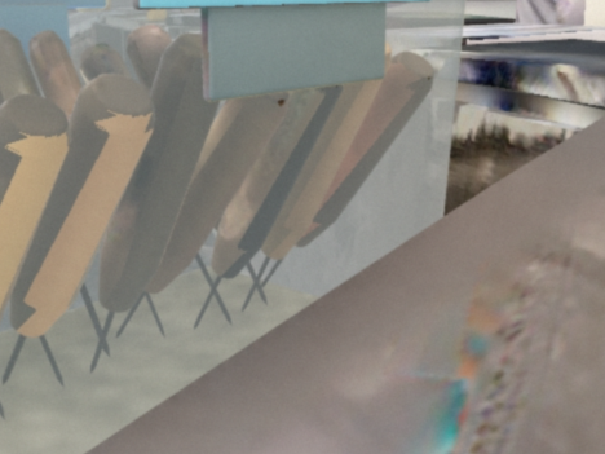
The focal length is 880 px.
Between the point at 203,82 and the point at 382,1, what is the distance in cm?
7.8

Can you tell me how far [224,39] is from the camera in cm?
24.2

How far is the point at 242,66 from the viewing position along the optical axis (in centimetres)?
24.9

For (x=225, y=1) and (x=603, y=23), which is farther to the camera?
(x=603, y=23)

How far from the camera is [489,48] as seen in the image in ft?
1.365

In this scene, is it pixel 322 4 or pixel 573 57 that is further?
pixel 573 57

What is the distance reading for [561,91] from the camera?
329mm

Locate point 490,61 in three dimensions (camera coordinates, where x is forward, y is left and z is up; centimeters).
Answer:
(36.9, -7.8, 6.9)

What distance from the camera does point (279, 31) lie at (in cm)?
25.8

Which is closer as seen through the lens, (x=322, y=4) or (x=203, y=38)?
(x=203, y=38)

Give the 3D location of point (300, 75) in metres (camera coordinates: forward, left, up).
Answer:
(0.268, 0.001, 0.046)

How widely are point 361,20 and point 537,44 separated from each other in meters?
0.181

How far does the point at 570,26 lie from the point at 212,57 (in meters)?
0.347

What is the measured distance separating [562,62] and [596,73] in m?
0.036

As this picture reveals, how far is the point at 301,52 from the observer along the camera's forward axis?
267 mm

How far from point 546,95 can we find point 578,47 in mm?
96

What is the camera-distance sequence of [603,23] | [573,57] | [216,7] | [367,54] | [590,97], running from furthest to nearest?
[603,23]
[573,57]
[590,97]
[367,54]
[216,7]

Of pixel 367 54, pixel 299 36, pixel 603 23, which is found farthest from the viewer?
pixel 603 23

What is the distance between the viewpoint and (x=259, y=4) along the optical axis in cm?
24.8

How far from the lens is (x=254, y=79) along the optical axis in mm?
253

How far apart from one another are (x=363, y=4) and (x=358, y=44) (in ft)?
0.042

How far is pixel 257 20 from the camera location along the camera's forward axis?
0.822ft

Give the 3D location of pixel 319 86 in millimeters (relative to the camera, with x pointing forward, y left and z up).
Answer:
(276, -5, 44)
